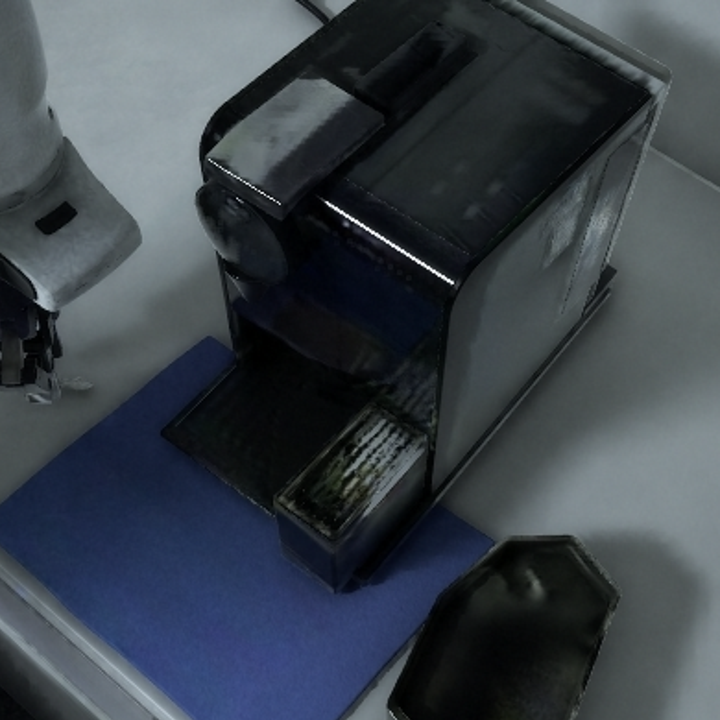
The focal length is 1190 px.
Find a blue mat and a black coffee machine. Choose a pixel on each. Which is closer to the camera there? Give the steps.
Blue mat: at (277, 647), depth ≈ 71.7 cm
Black coffee machine: at (399, 261), depth ≈ 59.0 cm
Compare the depths: 59.0 < 71.7
Answer: black coffee machine
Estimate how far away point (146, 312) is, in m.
0.847
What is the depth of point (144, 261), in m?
0.872
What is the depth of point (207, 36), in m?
1.002
